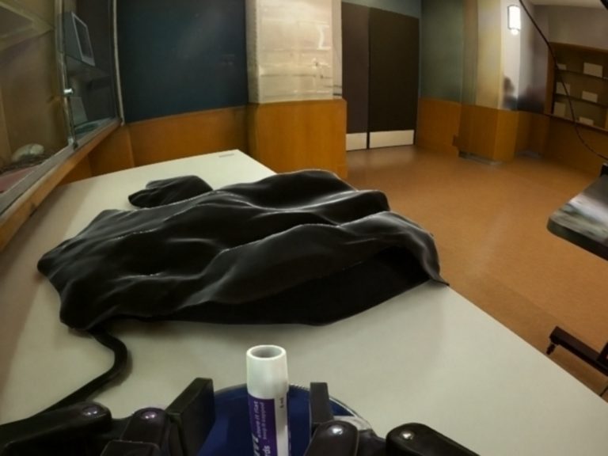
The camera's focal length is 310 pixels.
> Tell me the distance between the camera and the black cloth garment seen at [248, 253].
Estimated at 11.7in.
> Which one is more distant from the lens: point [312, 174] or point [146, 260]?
That's point [312, 174].
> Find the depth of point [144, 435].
Maybe 2.4in.
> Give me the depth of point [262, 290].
Close to 9.5in.
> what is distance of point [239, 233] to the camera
Estimated at 14.4in.
